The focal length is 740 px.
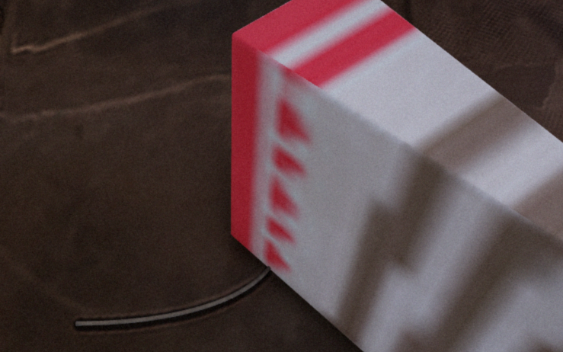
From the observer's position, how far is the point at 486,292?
0.160 metres

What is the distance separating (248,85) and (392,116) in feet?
0.136

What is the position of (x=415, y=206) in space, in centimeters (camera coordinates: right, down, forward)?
(2.9, 0.7, 15.9)

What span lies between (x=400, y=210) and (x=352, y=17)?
1.78 inches

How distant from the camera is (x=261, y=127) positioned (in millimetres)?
186

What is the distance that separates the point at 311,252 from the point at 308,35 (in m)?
0.069

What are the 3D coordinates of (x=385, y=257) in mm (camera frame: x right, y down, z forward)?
(25, 20, 181)

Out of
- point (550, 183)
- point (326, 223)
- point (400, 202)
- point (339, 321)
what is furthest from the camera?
point (339, 321)

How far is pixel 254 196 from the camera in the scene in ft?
0.706

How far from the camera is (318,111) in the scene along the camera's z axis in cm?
16.3

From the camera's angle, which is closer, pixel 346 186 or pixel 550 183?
pixel 550 183

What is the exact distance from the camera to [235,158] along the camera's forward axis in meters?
0.209

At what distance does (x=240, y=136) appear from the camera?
7.79 inches

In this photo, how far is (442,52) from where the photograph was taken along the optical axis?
0.528ft

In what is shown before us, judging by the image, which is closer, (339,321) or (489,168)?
(489,168)

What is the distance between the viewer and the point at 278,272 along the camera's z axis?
238mm

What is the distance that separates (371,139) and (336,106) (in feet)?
0.034

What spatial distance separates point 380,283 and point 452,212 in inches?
1.86

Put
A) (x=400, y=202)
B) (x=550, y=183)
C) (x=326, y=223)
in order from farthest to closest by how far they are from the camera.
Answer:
(x=326, y=223)
(x=400, y=202)
(x=550, y=183)

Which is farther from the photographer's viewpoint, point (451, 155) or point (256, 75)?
point (256, 75)

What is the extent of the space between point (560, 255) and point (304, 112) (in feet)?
0.205

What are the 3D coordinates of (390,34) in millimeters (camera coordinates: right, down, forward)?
(24, -31, 165)

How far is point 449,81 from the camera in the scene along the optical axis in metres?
0.156
